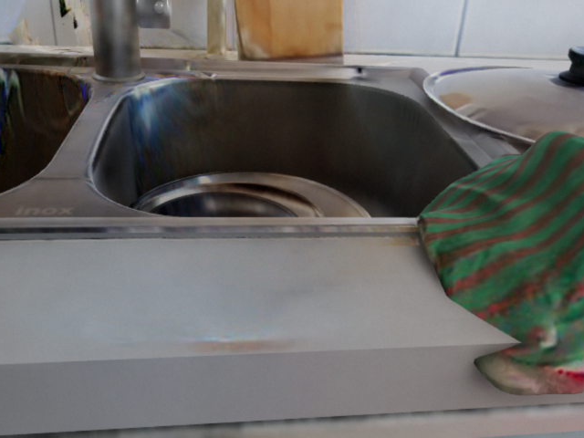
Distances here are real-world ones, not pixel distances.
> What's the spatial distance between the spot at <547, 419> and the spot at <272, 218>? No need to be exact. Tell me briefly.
The distance is about 19 centimetres.
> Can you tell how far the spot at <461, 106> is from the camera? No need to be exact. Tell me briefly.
Estimated at 56 centimetres.
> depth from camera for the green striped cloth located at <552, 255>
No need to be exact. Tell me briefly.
I'd estimate 30 centimetres.
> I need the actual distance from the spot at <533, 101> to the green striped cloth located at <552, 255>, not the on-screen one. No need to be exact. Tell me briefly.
About 28 centimetres.
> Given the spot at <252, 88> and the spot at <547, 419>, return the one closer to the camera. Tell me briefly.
The spot at <547, 419>, by the look of it.
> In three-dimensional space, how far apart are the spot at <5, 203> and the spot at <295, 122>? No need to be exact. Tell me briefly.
About 36 centimetres apart.
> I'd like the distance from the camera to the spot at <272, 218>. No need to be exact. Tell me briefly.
Close to 36 centimetres.
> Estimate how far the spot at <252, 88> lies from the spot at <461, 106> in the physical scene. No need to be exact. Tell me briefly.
Straight line: 22 centimetres.
